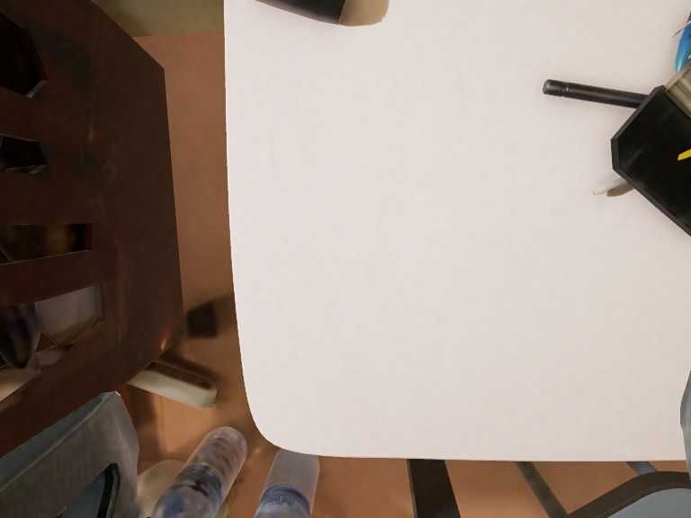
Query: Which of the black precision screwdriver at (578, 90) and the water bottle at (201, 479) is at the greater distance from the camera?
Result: The water bottle
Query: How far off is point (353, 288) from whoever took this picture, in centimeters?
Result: 39.3 centimeters
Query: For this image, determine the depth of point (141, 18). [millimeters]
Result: 911 millimeters
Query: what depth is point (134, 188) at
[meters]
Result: 0.802 meters
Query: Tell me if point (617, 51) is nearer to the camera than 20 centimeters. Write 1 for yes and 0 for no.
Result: 0
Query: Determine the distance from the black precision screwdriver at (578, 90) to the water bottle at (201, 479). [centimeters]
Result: 74.2 centimeters
